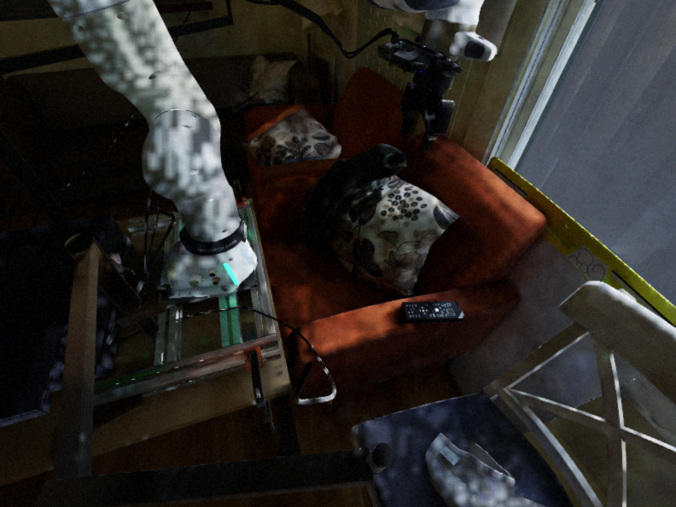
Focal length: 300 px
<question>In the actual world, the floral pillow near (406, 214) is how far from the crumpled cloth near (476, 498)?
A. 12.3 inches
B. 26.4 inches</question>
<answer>B. 26.4 inches</answer>
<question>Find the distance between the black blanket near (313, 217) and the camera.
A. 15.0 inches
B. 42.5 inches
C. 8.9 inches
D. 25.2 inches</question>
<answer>B. 42.5 inches</answer>
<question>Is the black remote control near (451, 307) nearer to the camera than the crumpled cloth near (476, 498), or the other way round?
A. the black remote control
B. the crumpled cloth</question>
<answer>B. the crumpled cloth</answer>
